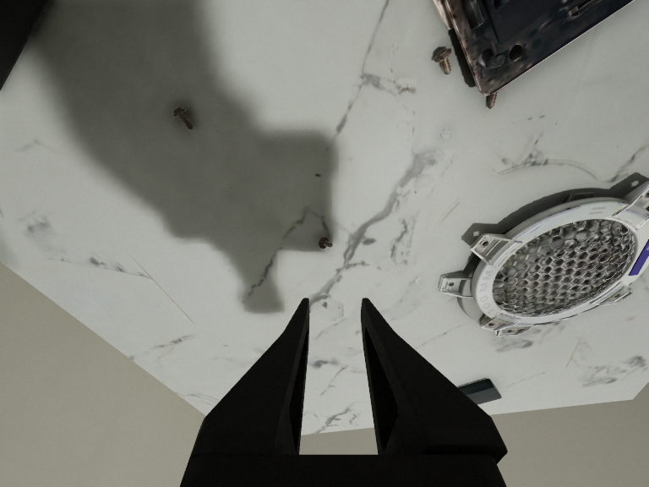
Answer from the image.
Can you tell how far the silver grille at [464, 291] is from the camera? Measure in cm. Around 18.9cm.
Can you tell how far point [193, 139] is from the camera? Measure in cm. Around 13.3cm.
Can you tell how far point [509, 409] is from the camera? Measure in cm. Around 32.0cm.
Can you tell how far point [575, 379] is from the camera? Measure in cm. Around 27.5cm.
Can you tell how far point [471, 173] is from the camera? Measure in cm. Around 14.3cm.
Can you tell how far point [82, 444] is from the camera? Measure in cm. Around 82.6cm.
